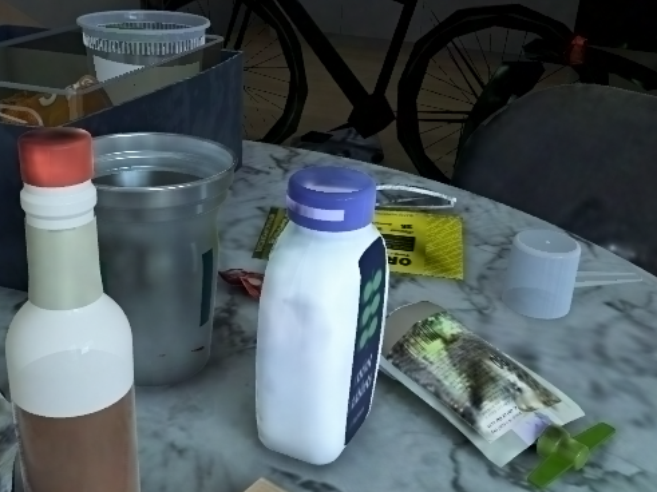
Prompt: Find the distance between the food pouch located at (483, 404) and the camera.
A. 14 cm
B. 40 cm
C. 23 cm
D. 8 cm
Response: B

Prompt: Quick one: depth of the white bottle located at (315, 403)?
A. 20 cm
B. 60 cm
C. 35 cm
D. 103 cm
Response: C

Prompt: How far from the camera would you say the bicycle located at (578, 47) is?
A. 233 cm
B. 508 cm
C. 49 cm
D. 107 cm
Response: A

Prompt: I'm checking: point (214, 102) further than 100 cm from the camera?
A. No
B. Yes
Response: A

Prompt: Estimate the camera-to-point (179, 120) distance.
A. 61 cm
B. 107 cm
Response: A

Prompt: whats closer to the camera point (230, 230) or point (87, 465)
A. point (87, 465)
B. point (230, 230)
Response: A

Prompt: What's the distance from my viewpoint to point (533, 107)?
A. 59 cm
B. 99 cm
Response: B

